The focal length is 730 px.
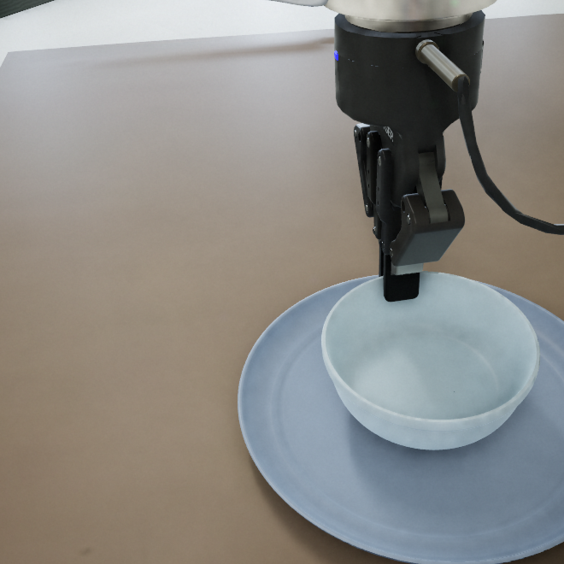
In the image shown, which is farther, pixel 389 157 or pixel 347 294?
pixel 347 294

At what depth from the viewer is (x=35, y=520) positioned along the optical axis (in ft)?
1.314

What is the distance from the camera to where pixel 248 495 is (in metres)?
0.407

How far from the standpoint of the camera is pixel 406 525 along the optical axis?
0.382 m

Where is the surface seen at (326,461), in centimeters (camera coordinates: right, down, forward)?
(2.6, 10.2, 41.6)

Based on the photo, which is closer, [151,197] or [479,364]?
[479,364]

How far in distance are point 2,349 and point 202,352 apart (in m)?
0.141

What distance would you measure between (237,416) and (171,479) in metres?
0.058

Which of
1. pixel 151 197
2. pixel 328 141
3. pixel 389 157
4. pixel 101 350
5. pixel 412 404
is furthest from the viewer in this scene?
pixel 328 141

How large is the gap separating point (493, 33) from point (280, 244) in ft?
1.722

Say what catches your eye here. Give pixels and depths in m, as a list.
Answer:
- bowl [402, 392]: 0.431 m

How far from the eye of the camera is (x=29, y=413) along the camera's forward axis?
46.2 centimetres

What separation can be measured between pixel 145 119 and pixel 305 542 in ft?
1.743

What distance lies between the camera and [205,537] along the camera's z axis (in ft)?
1.273

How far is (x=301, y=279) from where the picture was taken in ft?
1.822

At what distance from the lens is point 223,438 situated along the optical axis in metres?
0.439

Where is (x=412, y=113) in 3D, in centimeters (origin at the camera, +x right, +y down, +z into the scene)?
(6.4, -8.3, 35.6)

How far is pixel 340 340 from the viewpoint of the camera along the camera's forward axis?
444 mm
